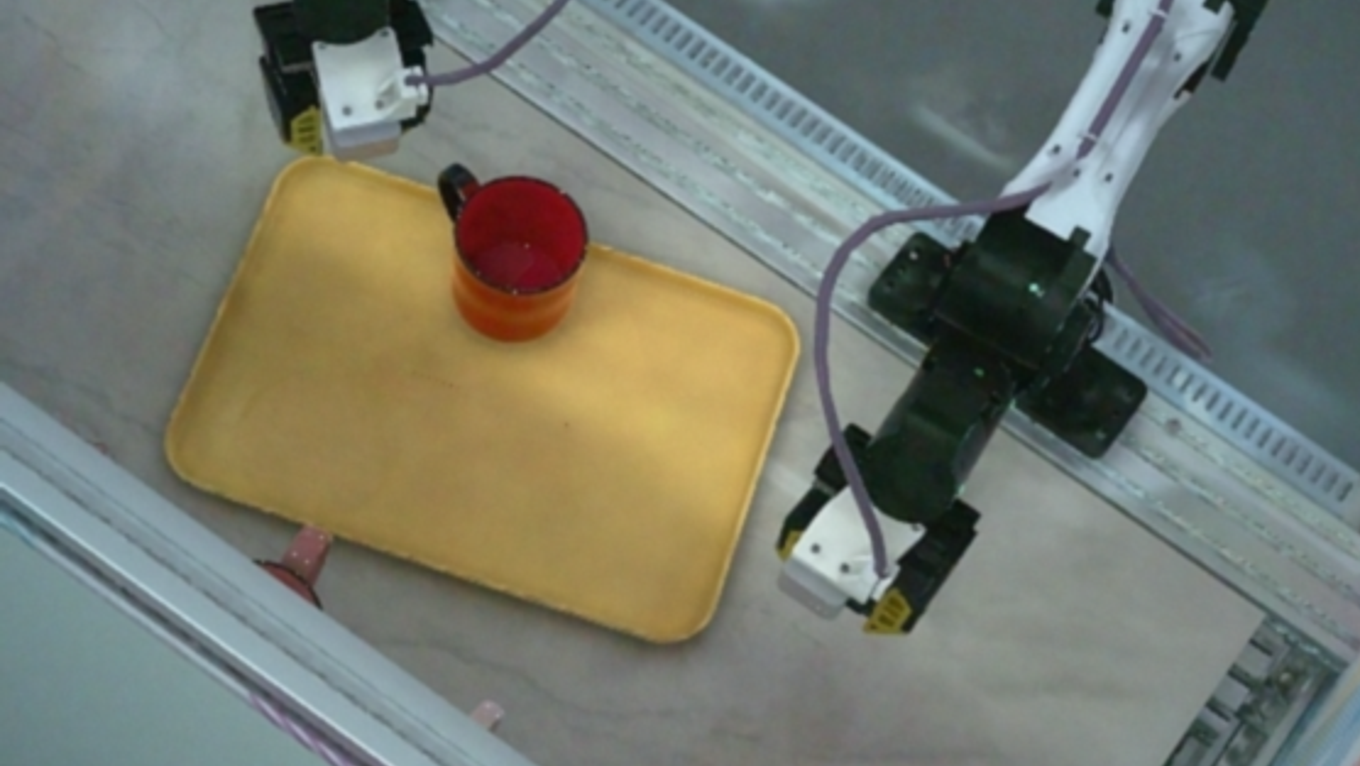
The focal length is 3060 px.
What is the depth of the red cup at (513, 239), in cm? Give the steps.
Real size: about 11.3 cm
Edge pixels: (513, 176), (513, 342)
Size in the image = 342 - 176 = 166 px
Depth = focal length * real size / size in the image = 3060 * 11.3 / 166 = 208.3 cm
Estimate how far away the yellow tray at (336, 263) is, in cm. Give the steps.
Real size: about 38.2 cm
Edge pixels: (220, 306), (755, 487)
Size in the image = sqrt((755 - 220)^2 + (487 - 306)^2) = 565 px
Depth = focal length * real size / size in the image = 3060 * 38.2 / 565 = 206.9 cm
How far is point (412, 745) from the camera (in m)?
0.985
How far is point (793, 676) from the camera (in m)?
2.024
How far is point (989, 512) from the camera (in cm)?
210.1
